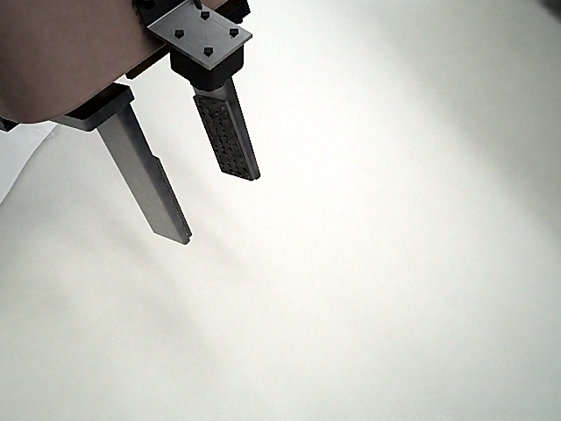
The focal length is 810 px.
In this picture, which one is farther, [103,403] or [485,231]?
[485,231]

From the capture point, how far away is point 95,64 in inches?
12.92

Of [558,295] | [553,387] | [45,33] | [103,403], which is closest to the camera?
[45,33]

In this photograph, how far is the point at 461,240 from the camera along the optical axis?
51.4cm

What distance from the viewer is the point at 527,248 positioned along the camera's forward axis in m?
0.52

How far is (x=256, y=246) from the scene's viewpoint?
0.50m

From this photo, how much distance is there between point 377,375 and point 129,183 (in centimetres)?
17.4

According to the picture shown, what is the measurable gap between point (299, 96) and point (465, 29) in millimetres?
157

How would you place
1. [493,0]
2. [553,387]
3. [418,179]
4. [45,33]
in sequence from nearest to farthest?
1. [45,33]
2. [553,387]
3. [418,179]
4. [493,0]

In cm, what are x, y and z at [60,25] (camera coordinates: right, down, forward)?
(-8.4, -7.1, 31.2)

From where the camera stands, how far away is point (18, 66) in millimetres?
310

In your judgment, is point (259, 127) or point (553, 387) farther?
point (259, 127)

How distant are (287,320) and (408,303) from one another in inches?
2.89

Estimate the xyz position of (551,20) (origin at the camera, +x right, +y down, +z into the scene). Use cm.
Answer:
(21.8, -15.2, 65.2)

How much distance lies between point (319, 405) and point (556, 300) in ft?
0.54

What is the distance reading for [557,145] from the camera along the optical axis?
0.57 m

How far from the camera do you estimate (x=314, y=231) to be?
507mm

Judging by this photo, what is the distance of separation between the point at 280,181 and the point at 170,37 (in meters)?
0.20

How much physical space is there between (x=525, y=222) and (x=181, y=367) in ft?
0.79

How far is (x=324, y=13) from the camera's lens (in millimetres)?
630

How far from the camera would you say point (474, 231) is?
1.702ft

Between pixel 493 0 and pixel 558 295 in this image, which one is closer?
pixel 558 295

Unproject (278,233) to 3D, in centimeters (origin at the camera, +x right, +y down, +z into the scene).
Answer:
(-0.1, 1.4, 50.3)
